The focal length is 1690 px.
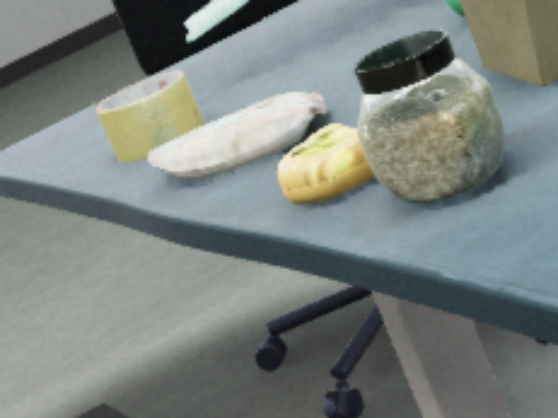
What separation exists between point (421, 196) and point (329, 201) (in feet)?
0.386

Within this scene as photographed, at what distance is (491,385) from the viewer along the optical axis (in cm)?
191.9

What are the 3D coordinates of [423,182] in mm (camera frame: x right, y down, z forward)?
(94, -17, 1104)

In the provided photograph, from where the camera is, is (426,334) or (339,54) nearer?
(339,54)

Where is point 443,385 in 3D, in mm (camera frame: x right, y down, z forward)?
(182, 195, 1889)

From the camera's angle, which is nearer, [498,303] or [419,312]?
[498,303]

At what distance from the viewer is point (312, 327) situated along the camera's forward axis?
3.163 metres

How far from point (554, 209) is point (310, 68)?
64.3 centimetres

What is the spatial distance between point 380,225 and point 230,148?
295 mm

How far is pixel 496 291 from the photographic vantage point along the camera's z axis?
94.1cm

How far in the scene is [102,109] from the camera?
5.135ft

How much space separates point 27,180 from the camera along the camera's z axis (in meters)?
1.671

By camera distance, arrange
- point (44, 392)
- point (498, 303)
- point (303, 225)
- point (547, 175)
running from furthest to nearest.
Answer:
point (44, 392) → point (303, 225) → point (547, 175) → point (498, 303)

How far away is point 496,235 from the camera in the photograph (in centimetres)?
101.9

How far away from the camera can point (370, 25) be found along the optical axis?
67.46 inches

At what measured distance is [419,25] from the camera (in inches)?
64.07

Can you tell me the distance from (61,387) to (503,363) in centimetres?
106.0
